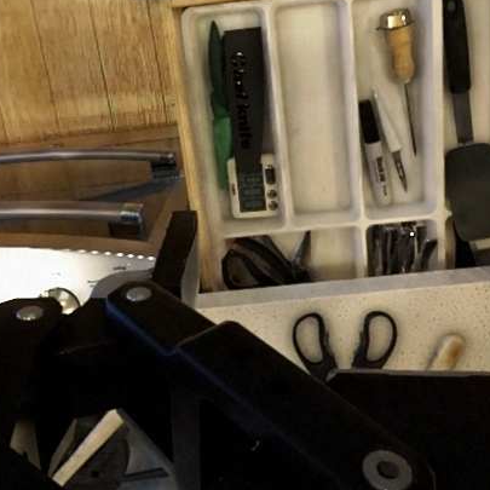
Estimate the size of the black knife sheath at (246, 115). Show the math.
Real size ≈ 17.3 cm
Edge pixels: (243, 29), (249, 172)
Size in the image = √((249 - 243)² + (172 - 29)²) = 143 px
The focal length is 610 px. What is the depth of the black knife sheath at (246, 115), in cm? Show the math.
Distance = focal length × real size / size in the image = 610 × 17.3 / 143 = 73.8 cm
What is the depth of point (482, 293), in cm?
66.2
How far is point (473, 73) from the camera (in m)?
0.745
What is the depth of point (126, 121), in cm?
153.9
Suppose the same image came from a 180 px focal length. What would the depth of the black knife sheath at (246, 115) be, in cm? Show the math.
Distance = focal length × real size / size in the image = 180 × 17.3 / 143 = 21.8 cm
